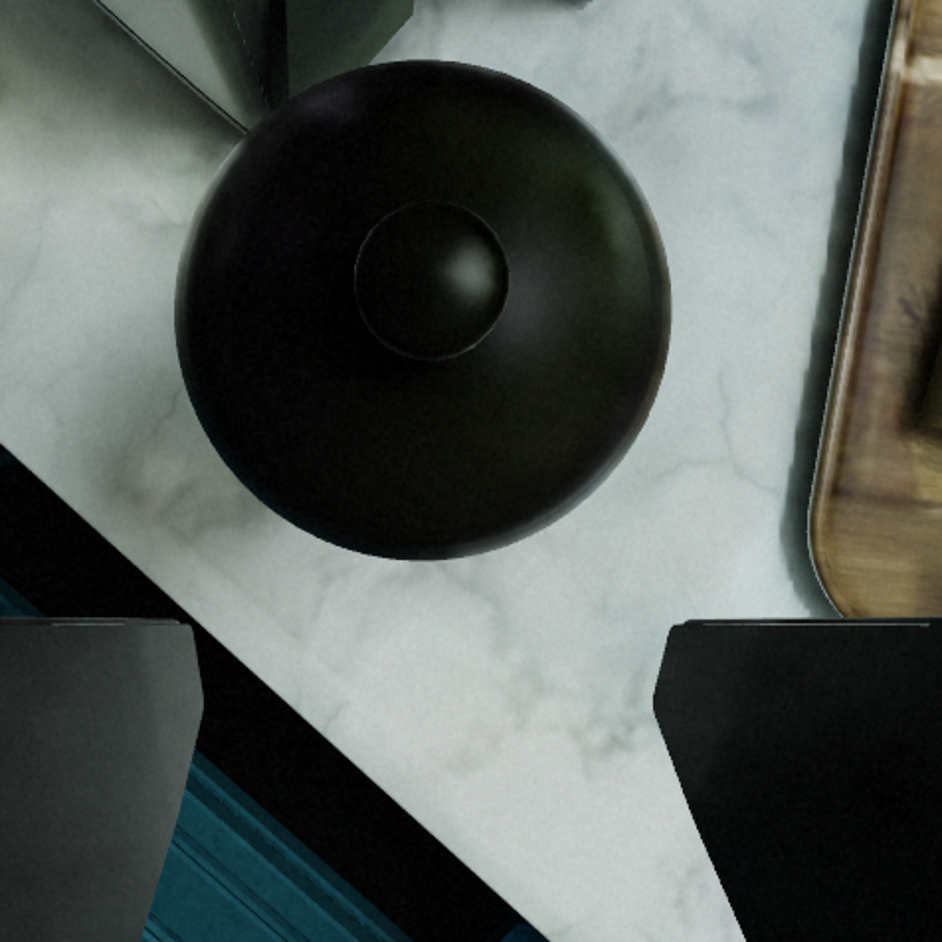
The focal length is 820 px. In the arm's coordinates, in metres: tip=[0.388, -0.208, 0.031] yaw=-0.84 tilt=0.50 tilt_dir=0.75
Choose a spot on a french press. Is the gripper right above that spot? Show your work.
French press: pixel (384, 311)
Going straight down, the gripper lands at: (409, 550)
Gap right in the picture ≈ -0.005 m
Gap up in the picture ≈ 0.041 m
Picture right, in the arm's axes = (cos(yaw), sin(yaw)) = (cos(-0.84), sin(-0.84)) = (0.667, -0.745)
Picture up, in the arm's axes = (-sin(yaw), cos(yaw)) = (0.745, 0.667)
Move = gap right × picture right + gap up × picture up = -0.005 × (0.667, -0.745) + 0.041 × (0.745, 0.667) = (0.027, 0.031) m
Goal = tip + move = (0.388, -0.208) + (0.027, 0.031) = (0.415, -0.177) m
Length of the move = √(0.027² + 0.031²) = 0.041 m
Lined up (within 0.02 m)? 0.041 ≥ 0.02, so no
